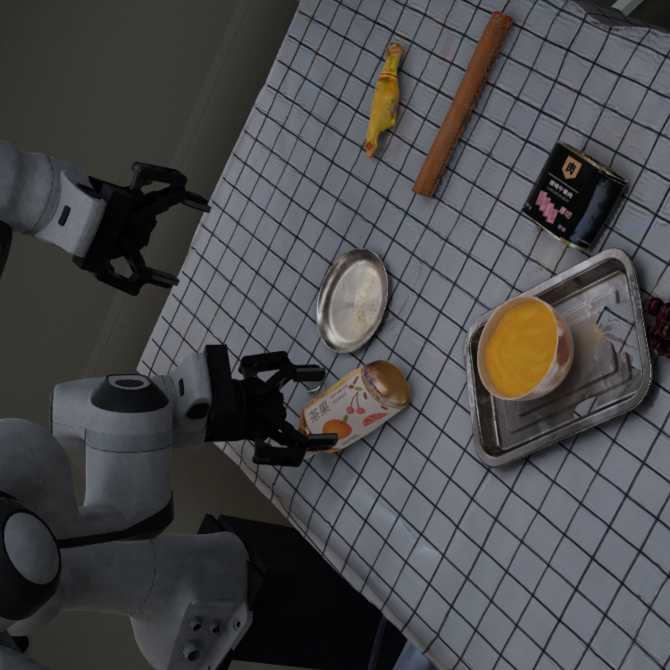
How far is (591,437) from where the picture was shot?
1.670 metres

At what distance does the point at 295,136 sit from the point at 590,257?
2.084ft

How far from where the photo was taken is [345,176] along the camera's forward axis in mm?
2103

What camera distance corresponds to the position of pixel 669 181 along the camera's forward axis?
1662 mm

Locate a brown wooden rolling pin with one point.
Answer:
[476,73]

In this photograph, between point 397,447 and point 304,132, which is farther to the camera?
point 304,132

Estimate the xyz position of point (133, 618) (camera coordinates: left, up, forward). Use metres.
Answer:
(0.262, -0.369, 2.054)

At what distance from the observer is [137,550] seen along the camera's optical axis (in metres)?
1.979

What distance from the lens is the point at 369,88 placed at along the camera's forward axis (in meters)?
2.102

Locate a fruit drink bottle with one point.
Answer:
(366, 394)

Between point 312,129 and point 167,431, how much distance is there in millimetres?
599

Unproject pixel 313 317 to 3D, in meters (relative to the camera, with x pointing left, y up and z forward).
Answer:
(0.029, 0.023, 2.088)

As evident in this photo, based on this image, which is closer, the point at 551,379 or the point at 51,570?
the point at 51,570

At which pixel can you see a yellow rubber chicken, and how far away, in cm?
(386, 107), 202.5 cm

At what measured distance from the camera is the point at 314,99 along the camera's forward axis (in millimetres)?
2193

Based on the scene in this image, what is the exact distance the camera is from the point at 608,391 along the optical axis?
1.664 m

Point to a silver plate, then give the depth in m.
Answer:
(360, 287), 2.023 m

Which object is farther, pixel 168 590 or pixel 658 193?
pixel 168 590

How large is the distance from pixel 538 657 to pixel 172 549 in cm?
55.7

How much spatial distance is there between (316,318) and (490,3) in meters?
0.459

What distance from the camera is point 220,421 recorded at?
181.6 cm
